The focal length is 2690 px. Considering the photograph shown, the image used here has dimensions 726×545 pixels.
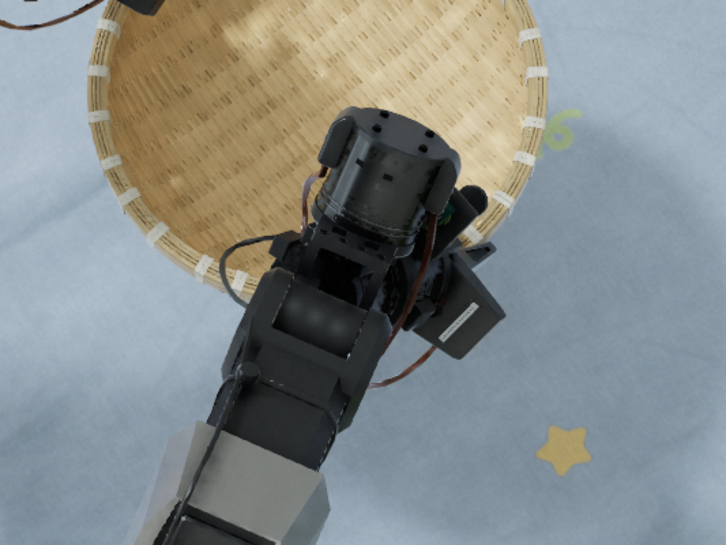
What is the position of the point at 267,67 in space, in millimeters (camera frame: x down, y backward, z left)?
(-131, -1719, 61)

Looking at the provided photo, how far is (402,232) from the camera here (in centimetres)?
144.7

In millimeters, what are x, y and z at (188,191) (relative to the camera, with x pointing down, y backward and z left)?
(-51, -1683, 109)

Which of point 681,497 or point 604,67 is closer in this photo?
point 681,497

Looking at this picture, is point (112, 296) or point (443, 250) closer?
point (443, 250)

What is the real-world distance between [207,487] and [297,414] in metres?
0.077

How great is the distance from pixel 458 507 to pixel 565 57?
1.091 feet

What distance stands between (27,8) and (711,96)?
485 millimetres

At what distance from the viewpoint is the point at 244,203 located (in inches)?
66.41

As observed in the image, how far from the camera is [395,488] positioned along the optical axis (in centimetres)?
176.7

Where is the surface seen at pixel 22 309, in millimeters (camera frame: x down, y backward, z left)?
(25, -1827, 231)

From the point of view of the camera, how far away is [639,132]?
1.849m

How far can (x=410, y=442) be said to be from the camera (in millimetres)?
1778

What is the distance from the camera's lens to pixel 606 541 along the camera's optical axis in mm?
1746

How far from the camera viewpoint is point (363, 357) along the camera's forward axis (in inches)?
54.18

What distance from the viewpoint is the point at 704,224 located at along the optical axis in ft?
5.978

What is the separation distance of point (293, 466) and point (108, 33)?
436mm

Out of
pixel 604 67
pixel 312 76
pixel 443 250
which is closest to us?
pixel 443 250

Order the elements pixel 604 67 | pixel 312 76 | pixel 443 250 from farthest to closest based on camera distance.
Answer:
pixel 604 67 > pixel 312 76 > pixel 443 250

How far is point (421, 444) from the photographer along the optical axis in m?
1.776

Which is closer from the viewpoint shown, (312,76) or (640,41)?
(312,76)

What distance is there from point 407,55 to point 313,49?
60mm

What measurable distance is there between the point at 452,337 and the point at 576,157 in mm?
336
